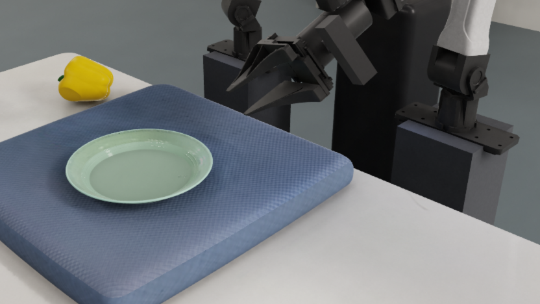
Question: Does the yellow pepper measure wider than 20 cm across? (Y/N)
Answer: N

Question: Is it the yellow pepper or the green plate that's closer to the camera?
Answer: The green plate

